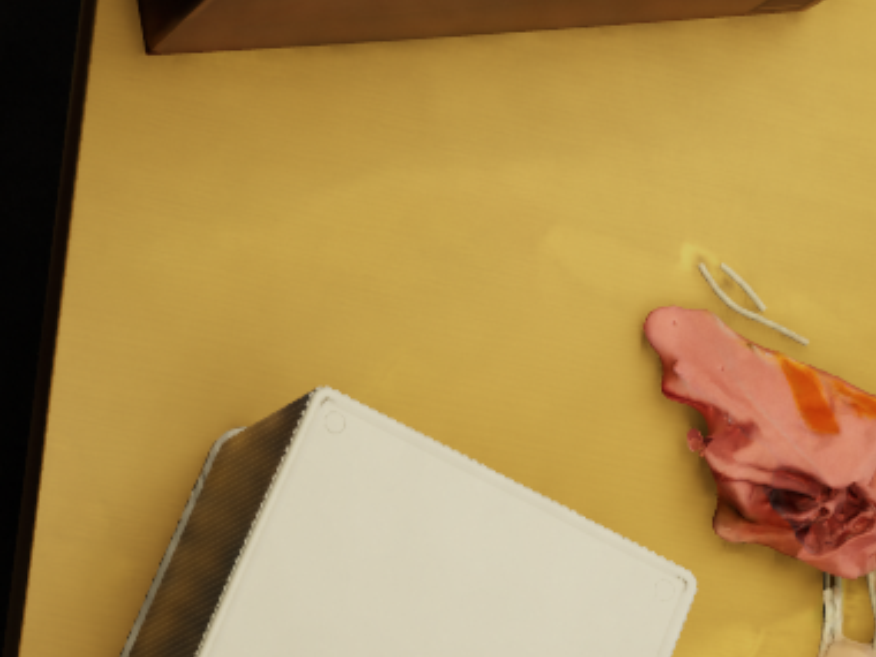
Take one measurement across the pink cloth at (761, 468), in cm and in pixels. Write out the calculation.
Physical size ≈ 12.4 cm
Edge pixels: (726, 540), (811, 366)
Size in the image = √((811 − 726)² + (540 − 366)²) = 194 px
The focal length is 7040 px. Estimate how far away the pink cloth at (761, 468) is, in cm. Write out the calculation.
Depth = focal length × physical size / size in the image = 7040 × 12.4 / 194 = 450.0 cm
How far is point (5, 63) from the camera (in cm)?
519.1
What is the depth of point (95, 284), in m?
4.384
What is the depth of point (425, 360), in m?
4.462
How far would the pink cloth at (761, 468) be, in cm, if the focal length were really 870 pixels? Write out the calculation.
Depth = focal length × physical size / size in the image = 870 × 12.4 / 194 = 55.6 cm
